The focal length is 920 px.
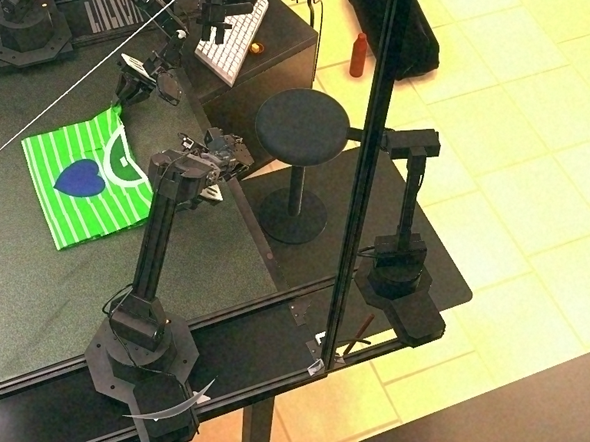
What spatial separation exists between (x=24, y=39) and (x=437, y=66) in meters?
1.61

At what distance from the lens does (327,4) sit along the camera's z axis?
140.18 inches

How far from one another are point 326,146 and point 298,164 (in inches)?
3.60

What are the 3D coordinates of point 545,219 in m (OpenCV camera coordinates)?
(0.822, -0.004, 3.027)

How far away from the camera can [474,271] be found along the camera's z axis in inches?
113.85

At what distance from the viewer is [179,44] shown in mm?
2061

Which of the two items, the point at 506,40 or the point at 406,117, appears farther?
the point at 506,40

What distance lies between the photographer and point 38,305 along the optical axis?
6.106 ft

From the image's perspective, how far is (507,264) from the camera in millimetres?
2915

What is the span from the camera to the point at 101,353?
1.77 metres

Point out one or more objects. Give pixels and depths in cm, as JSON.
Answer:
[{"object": "red bottle", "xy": [358, 47], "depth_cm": 322.5}]

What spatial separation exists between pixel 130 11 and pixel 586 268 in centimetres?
161.3

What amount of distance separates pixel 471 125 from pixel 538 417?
62.87 inches

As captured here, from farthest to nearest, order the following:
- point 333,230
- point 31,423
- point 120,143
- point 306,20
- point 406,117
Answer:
1. point 306,20
2. point 406,117
3. point 333,230
4. point 120,143
5. point 31,423

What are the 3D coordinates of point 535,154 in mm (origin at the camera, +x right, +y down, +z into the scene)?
(834, -230, 3189)

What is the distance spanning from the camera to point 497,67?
3425 mm

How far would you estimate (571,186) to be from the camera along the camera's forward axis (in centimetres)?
311.6

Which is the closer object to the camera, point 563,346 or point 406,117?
point 563,346
